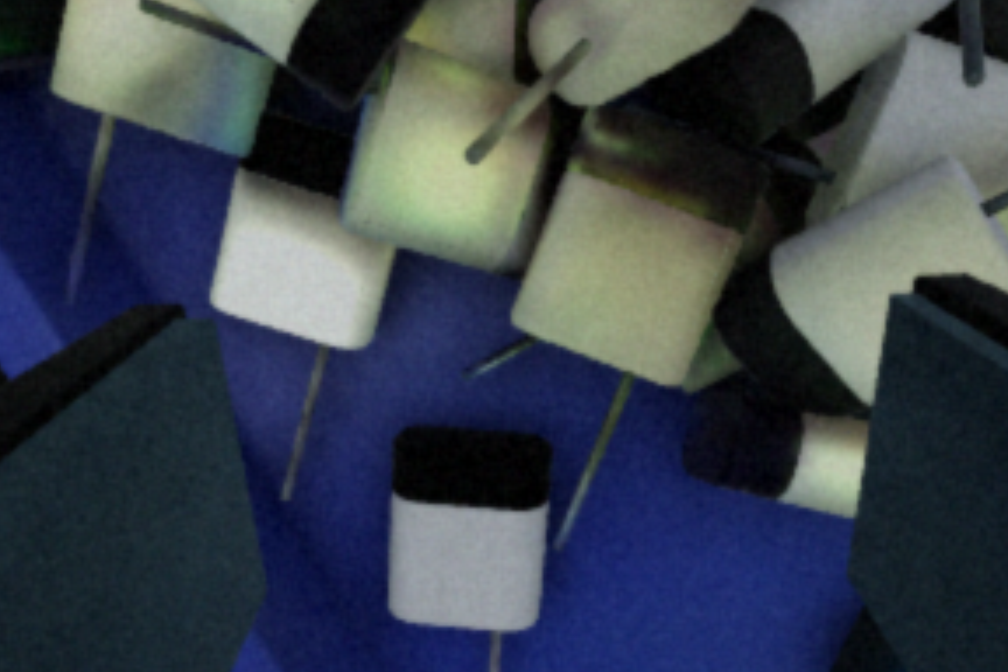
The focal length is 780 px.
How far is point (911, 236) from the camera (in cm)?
13.3
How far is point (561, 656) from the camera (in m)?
0.217
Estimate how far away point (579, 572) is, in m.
0.210
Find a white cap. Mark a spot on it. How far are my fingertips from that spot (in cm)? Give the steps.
Where the fingertips would meet: at (548, 454), depth: about 7.0 cm
White cap: at (495, 495), depth: about 18.5 cm
Ahead = object depth - fingertip depth = 18.5 - 7.0 = 11.5 cm
Right of the fingertips: about -0.5 cm
Down from the fingertips: about 2.2 cm
Distance = sqrt(ahead^2 + right^2 + down^2) = sqrt(11.5^2 + (-0.5)^2 + 2.2^2) = 11.7 cm
